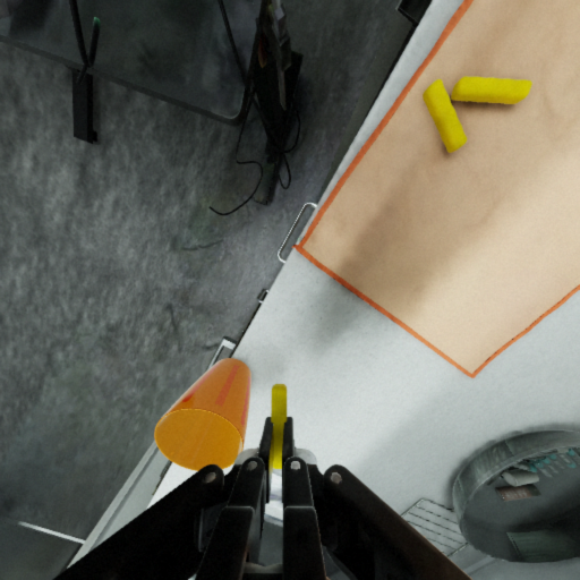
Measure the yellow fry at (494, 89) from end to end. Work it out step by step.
True size ≈ 5.5 cm
Endpoints: (453, 87), (528, 92)
Apparent size = √((528 − 453)² + (92 − 87)²) = 75 px
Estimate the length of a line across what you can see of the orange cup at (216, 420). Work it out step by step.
True size ≈ 7.0 cm
Endpoints: (185, 391), (243, 445)
Apparent size = √((243 − 185)² + (445 − 391)²) = 79 px
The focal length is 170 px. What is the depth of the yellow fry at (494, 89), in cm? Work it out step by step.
Distance from the camera = focal length × true size / apparent size = 170 × 5.5 / 75 = 12.5 cm
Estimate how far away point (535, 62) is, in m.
0.131
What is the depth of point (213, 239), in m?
1.027
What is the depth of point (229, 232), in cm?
101.4
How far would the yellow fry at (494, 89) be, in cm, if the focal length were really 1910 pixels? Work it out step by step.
Distance from the camera = focal length × true size / apparent size = 1910 × 5.5 / 75 = 140.1 cm
